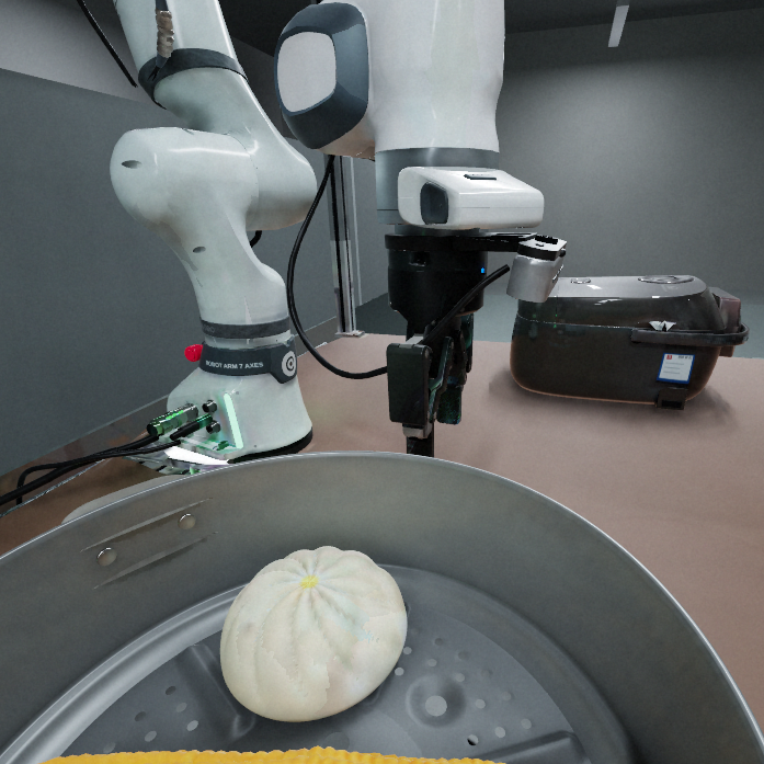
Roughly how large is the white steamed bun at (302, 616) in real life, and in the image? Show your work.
True span: about 6.9 cm
Endpoints: (275, 561), (348, 708)
Apparent span = sqrt((348 - 275)^2 + (708 - 561)^2) = 164 px
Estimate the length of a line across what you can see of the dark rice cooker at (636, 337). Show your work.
True span: about 36.0 cm
Endpoints: (514, 323), (734, 349)
Apparent span = sqrt((734 - 514)^2 + (349 - 323)^2) = 222 px
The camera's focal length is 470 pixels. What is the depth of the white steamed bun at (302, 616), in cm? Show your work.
Depth = focal length * true span / apparent span = 470 * 6.9 / 164 = 19.8 cm
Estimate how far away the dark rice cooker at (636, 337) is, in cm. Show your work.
Depth = focal length * true span / apparent span = 470 * 36.0 / 222 = 76.2 cm
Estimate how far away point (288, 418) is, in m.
0.656
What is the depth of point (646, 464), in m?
0.641
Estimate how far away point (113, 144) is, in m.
1.209
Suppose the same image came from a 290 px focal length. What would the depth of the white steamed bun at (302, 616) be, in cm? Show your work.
Depth = focal length * true span / apparent span = 290 * 6.9 / 164 = 12.2 cm
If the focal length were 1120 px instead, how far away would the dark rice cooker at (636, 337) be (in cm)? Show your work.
Depth = focal length * true span / apparent span = 1120 * 36.0 / 222 = 181.6 cm
